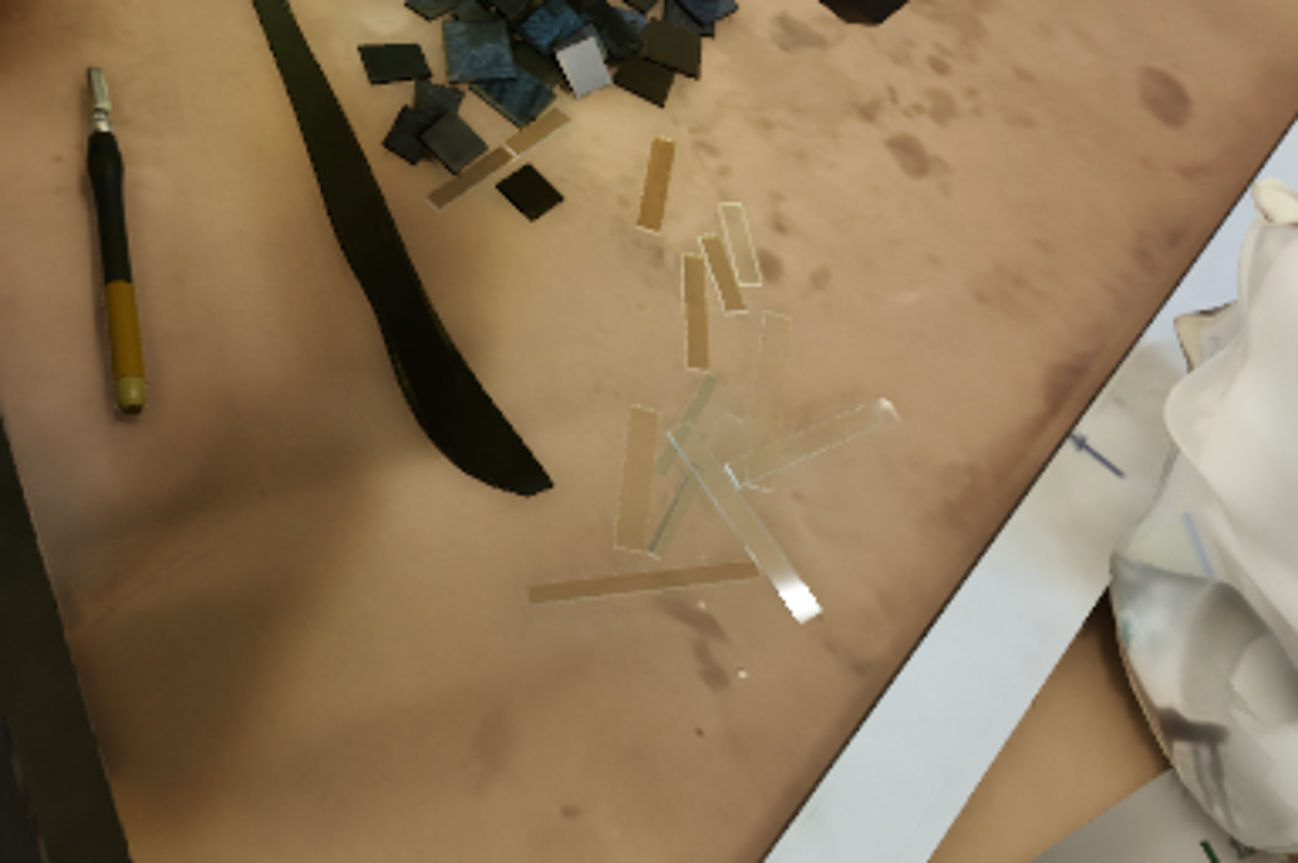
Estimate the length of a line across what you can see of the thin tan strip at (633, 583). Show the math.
True size ≈ 10.0 cm
Edge pixels: (526, 596), (756, 569)
Size in pixels = √((756 - 526)² + (596 - 569)²) = 232 px
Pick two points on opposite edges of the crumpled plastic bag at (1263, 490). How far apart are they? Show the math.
True size ≈ 25.0 cm
Edge pixels: (1248, 225), (1284, 852)
Size in pixels = √((1284 - 1248)² + (852 - 225)²) = 628 px
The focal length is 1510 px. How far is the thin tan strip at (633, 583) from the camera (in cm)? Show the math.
Distance from the camera = focal length × true size / size in pixels = 1510 × 10.0 / 232 = 65.1 cm
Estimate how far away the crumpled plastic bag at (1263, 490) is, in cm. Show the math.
Distance from the camera = focal length × true size / size in pixels = 1510 × 25.0 / 628 = 60.1 cm
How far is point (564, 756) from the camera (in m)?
0.58
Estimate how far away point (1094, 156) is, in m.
0.80
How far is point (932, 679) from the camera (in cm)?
60.3
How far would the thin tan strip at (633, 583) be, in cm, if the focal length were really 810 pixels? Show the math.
Distance from the camera = focal length × true size / size in pixels = 810 × 10.0 / 232 = 34.9 cm
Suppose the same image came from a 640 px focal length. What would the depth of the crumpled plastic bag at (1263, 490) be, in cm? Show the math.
Distance from the camera = focal length × true size / size in pixels = 640 × 25.0 / 628 = 25.5 cm
